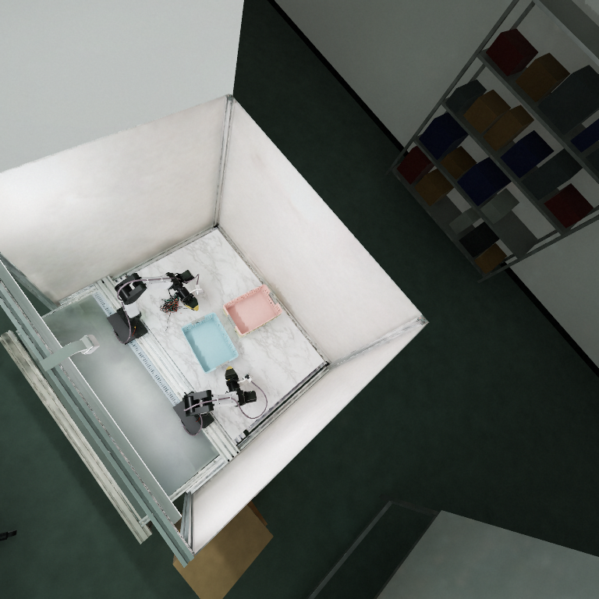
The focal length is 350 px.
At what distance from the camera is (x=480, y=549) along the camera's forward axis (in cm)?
166.3

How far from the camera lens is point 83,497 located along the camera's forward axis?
2.234m

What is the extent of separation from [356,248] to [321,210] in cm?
21.4

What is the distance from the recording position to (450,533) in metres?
1.878

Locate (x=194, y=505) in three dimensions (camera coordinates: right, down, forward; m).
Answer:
(-0.452, 0.886, 1.498)

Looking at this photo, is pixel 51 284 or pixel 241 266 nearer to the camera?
pixel 51 284

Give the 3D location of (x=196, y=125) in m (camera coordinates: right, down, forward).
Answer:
(-0.443, -0.744, 1.491)

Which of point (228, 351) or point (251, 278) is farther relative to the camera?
point (251, 278)

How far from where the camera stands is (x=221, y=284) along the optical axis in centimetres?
216.6

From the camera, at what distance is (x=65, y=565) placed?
2098 mm

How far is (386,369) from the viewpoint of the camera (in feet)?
10.362

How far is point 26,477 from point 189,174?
2152 millimetres

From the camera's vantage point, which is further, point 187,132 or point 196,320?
point 196,320

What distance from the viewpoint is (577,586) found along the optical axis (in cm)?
124.7

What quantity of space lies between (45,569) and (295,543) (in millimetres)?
1539

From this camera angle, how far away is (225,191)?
1999 mm

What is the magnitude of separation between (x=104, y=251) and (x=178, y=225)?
0.446m
